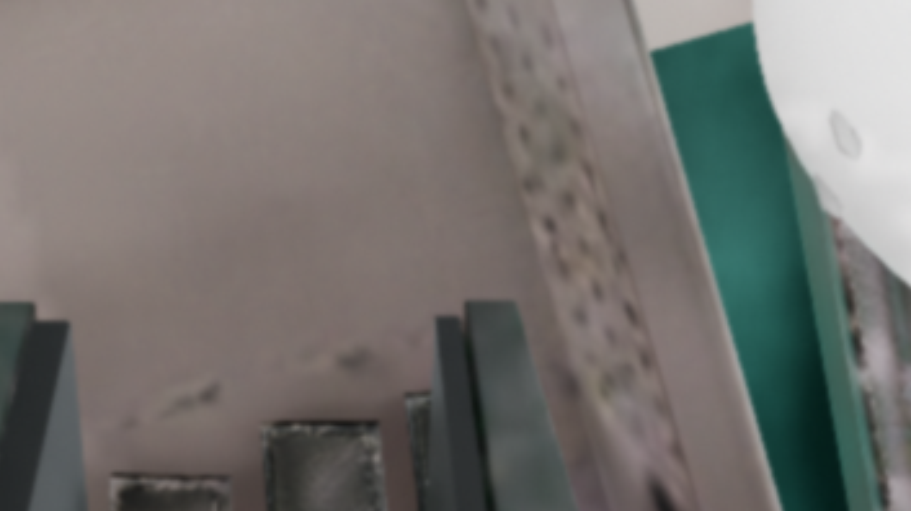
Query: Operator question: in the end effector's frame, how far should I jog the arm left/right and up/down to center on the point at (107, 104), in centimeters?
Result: left: 2.1 / down: 1.1
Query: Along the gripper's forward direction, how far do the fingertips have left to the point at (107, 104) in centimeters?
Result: 7.4
